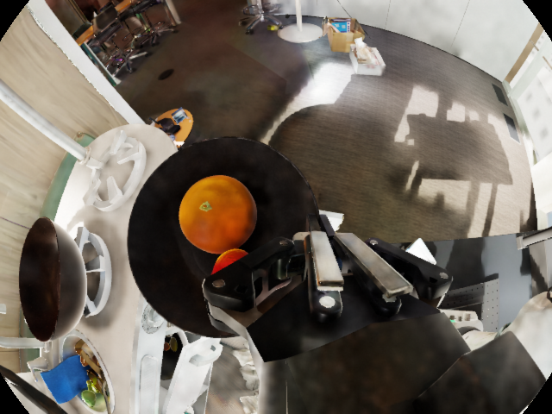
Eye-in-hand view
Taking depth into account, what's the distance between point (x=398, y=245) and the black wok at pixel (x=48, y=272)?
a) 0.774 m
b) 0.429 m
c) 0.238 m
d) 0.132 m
a

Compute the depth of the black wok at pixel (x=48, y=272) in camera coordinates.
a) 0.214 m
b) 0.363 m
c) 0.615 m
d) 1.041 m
a

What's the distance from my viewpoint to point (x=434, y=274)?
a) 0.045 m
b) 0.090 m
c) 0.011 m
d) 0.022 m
b

